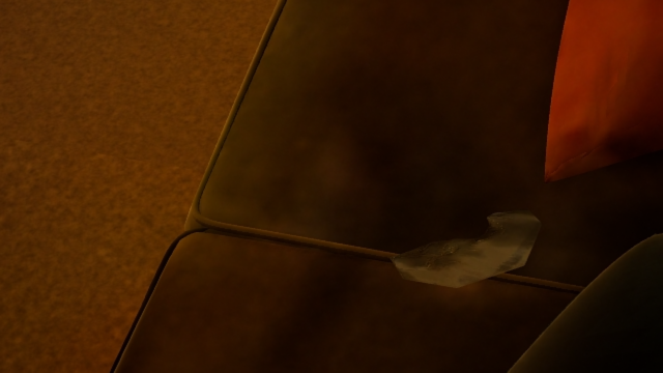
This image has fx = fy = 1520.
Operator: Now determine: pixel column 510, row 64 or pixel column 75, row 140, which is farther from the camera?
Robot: pixel column 75, row 140
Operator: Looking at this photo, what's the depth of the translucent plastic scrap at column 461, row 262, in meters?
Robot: approx. 0.944 m
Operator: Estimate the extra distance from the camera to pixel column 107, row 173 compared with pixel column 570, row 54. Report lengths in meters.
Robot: approx. 0.704 m
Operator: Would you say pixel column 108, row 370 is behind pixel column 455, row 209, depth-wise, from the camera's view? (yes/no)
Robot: yes
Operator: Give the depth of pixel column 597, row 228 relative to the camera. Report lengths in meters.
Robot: approx. 0.972 m
